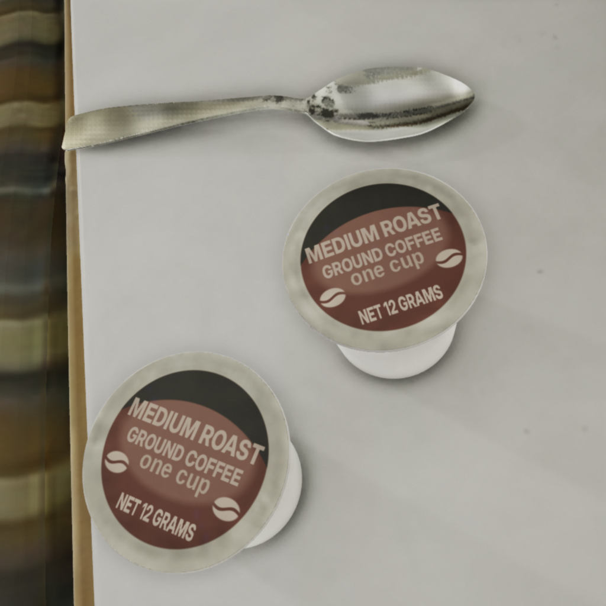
Measured in 3D, the distance from the silver spoon at pixel 386,112 to the coffee pod at pixel 219,427 is thirteen centimetres.
Looking through the camera, the silver spoon at pixel 386,112 is about twenty-two centimetres away.
From the lens, the coffee pod at pixel 219,427 is about fourteen centimetres away.
The estimated distance from point 564,510 to point 296,497 is seven centimetres.
The camera is separated from point 38,271 by thirty centimetres.
Looking through the camera, point 296,497 is about seventeen centimetres away.
Ranking point 390,554 and point 296,187 by depth, the farther comes out as point 296,187.
